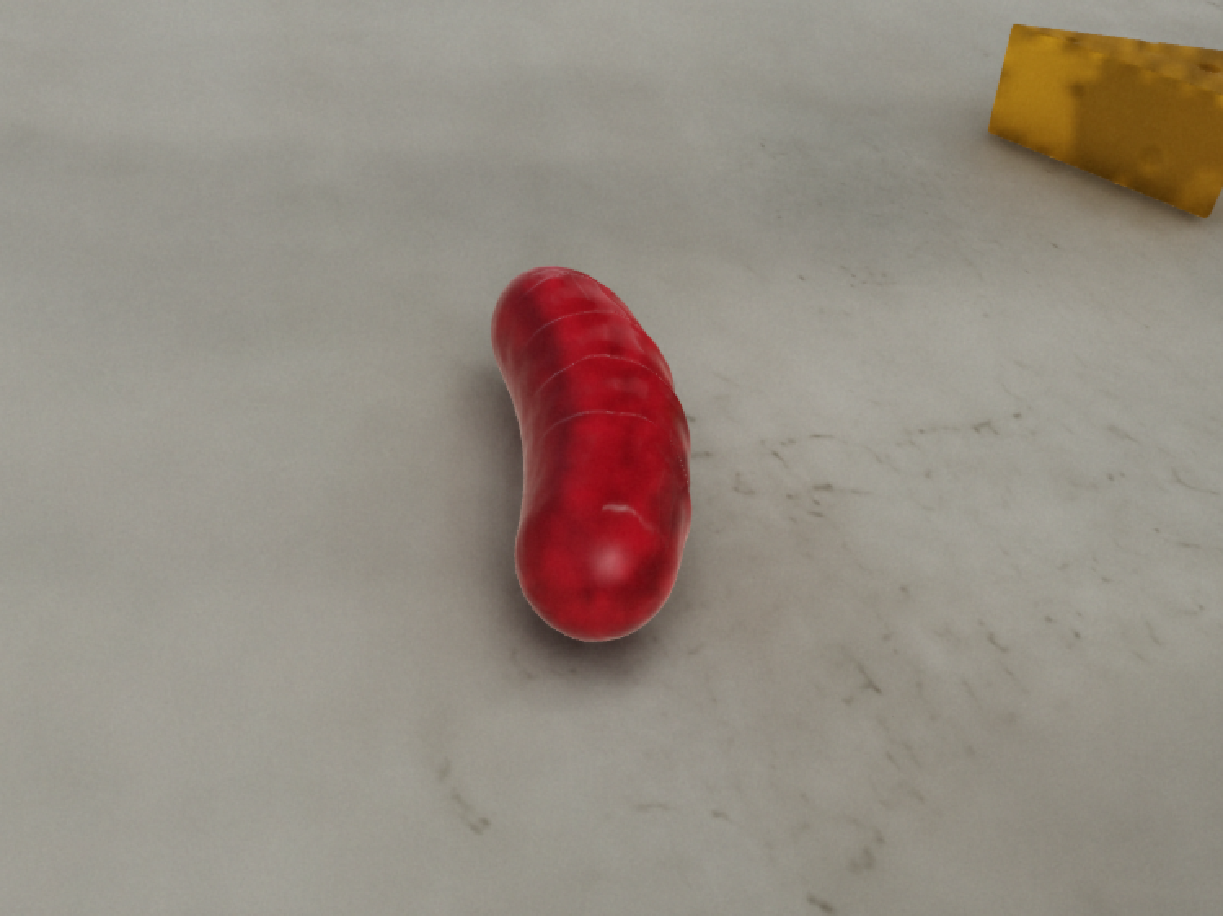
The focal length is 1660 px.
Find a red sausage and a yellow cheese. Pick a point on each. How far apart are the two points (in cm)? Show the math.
Red sausage: pixel (571, 431), depth ≈ 27.0 cm
Yellow cheese: pixel (1174, 121), depth ≈ 45.5 cm
Offset across the image ≈ 18.4 cm
Depth offset = 45.5 − 27.0 = 18.5 cm
Straight-line distance = √(offset across the image² + depth offset²) = √(18.4² + 18.5²) = 26.1 cm
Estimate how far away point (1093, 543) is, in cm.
31.2
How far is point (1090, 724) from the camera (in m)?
0.267
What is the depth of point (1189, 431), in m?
0.355
